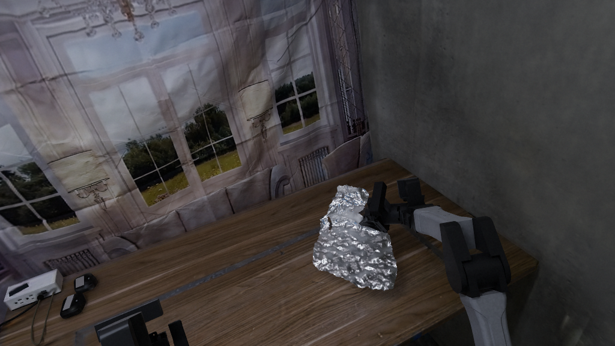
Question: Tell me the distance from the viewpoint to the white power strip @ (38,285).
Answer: 1132 millimetres

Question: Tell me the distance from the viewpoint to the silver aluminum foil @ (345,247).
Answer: 1081 millimetres

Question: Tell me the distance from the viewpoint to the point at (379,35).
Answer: 1412 millimetres

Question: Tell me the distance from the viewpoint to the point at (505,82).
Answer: 981 millimetres

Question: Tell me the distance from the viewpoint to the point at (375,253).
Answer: 1050 millimetres

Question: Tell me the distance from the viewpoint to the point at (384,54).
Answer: 1427 millimetres

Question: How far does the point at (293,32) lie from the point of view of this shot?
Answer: 1225 millimetres

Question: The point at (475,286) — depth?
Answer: 625 millimetres

